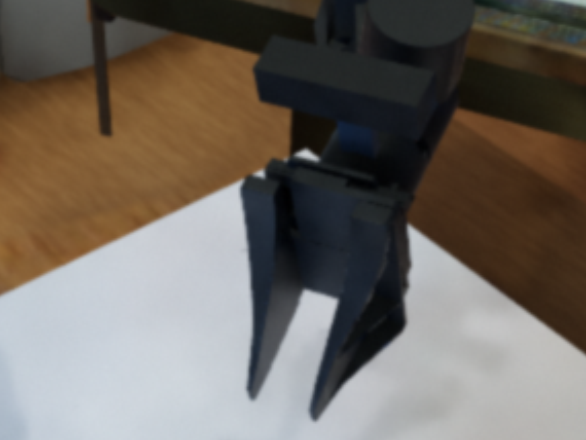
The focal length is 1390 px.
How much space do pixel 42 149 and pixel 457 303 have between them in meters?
1.445

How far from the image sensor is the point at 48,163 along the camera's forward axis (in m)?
2.212

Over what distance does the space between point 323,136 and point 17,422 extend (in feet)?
1.969

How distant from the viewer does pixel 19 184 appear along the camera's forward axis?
7.120ft

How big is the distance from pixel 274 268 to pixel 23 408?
188 mm

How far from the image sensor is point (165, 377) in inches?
33.23

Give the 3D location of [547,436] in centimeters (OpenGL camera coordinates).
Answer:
(14.9, -12.7, -81.4)

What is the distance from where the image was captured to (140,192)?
2160mm

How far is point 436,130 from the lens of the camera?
31.32 inches

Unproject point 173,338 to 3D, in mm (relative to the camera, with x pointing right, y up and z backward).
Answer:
(-75, -74, -870)

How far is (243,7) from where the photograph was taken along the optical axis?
4.181 ft

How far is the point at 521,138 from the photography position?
2.288m

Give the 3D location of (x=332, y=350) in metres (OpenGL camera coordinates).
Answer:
(0.021, -0.069, -0.738)

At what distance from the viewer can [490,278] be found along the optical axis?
6.633 ft

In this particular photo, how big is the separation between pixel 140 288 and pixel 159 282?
0.043 ft

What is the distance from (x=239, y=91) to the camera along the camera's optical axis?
2.378 m

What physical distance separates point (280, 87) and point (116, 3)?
0.651m
